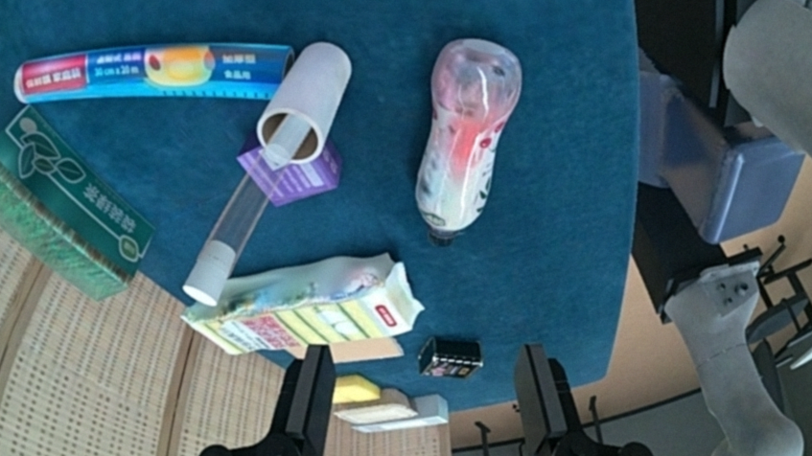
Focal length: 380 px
Question: If you want to line up with the white cardboard tube at 317,91, is it a left or a right move?
Answer: left

Question: Give the lateral move that would center the gripper on the yellow package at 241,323. Measure in meters.
Answer: 0.244 to the left

Question: How far is the clear test tube at 272,164 in front of your fingers, counting only the gripper's forward direction in meters? Number only.
Answer: 0.118

Question: Is the clear test tube at 272,164 to the gripper's left or to its right?
Answer: left

Question: Is the gripper more to the left than the plastic bottle at 471,95 is? True or false?
Answer: true

Question: How far do I need to slide sideways to line up with the blue cling film roll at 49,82 in meters?
Answer: 0.333 to the left

